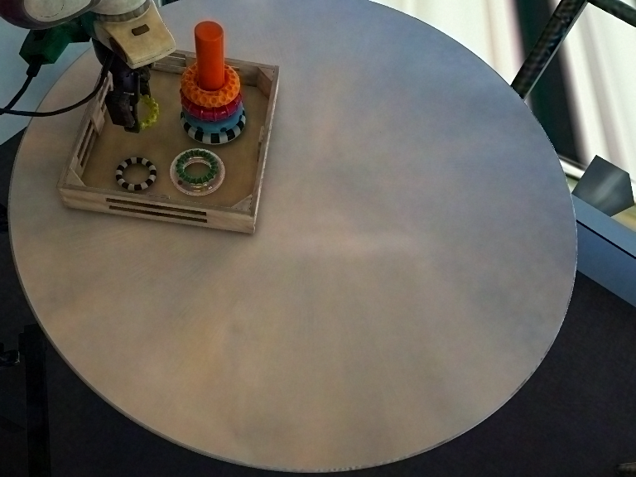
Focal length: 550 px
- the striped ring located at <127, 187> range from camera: 842 millimeters
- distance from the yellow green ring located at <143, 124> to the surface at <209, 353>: 362 millimeters
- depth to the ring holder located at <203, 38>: 754 millimeters
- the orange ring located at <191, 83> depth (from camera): 833 millimeters
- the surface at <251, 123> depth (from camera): 941 millimeters
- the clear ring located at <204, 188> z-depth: 845 millimeters
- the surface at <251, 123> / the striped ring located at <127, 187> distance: 233 millimeters
